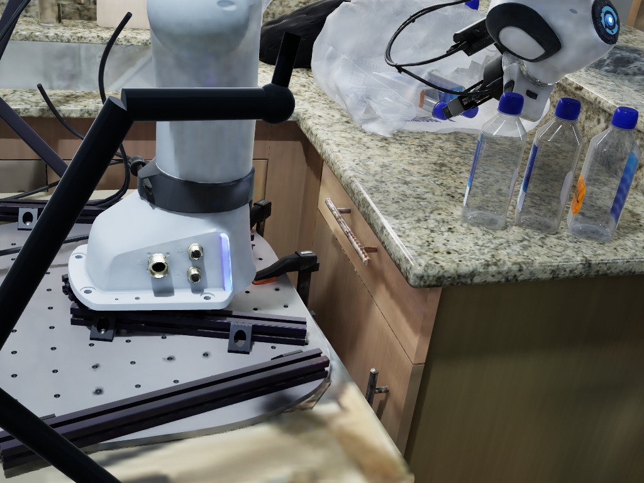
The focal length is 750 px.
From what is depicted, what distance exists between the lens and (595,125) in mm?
1325

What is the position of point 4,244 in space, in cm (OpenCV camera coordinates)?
(-42.4, 0.4, 100.6)

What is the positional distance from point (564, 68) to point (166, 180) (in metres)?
0.615

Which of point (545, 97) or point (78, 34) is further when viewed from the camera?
point (78, 34)

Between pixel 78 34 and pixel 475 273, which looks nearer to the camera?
pixel 475 273

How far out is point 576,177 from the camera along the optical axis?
1250 mm

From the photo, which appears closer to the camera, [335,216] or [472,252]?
[472,252]

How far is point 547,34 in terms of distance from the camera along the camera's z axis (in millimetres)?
1043

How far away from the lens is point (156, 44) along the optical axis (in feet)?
2.402

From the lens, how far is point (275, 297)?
97.6cm

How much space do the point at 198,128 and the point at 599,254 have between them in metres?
0.562

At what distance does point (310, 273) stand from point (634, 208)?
1.700ft

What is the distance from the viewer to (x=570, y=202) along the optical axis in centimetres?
115.1

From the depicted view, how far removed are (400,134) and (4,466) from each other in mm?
876

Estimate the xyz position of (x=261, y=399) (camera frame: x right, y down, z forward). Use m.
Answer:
(-0.064, 0.168, 0.798)

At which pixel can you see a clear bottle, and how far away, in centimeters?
(506, 141), 97.5 centimeters

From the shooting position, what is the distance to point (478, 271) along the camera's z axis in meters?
0.944

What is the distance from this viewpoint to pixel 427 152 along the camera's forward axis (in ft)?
4.166
